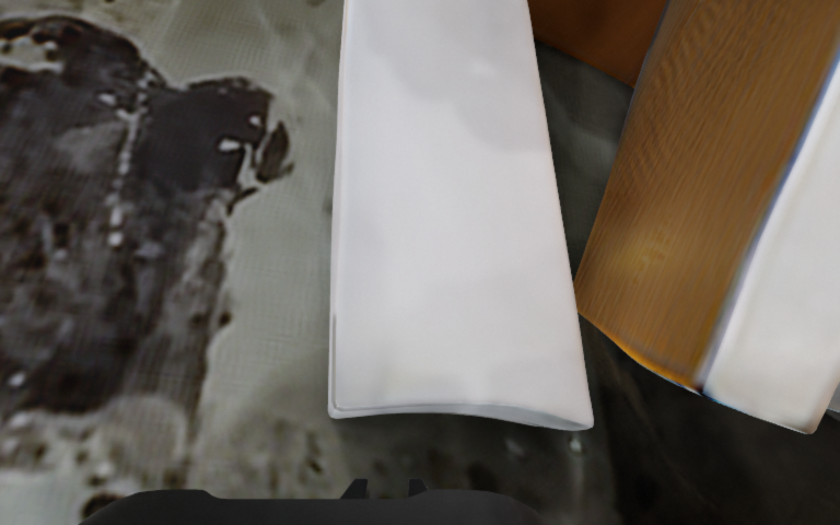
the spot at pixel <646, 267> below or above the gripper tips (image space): above
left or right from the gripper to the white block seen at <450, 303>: right
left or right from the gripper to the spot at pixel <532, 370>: right
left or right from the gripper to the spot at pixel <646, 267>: right
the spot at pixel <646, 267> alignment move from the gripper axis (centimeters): right 9.0; up 5.8
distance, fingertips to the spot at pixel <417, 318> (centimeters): 5.4
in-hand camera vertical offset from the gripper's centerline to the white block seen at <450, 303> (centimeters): up 4.6
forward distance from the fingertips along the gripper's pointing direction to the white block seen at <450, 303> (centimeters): 3.8
